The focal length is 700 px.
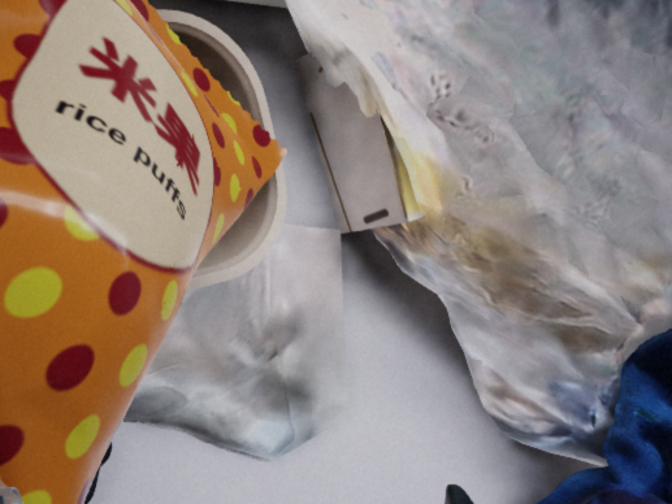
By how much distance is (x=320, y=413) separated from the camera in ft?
1.19

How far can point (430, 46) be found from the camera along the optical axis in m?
0.30

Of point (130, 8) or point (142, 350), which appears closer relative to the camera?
point (142, 350)

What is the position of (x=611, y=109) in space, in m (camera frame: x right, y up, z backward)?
(0.121, 0.062, -0.312)

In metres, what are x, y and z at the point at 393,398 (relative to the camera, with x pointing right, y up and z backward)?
(0.032, -0.082, -0.396)

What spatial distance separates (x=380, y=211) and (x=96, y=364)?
21.5 centimetres

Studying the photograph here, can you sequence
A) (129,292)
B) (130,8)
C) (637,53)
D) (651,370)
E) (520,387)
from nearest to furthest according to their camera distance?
(129,292)
(130,8)
(637,53)
(651,370)
(520,387)

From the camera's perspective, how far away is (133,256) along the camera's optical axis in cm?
15.5

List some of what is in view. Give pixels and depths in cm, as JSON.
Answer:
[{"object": "small box", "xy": [351, 166], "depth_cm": 35.9}]

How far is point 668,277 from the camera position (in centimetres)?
34.8

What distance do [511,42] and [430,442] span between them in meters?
0.23

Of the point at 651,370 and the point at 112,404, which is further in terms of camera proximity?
the point at 651,370

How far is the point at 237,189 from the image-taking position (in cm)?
24.6

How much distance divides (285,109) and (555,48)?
13.9 centimetres

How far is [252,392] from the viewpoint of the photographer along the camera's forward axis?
333mm

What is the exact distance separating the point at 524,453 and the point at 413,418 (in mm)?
96

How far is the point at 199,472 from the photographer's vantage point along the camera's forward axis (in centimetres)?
32.8

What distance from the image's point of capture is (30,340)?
0.467ft
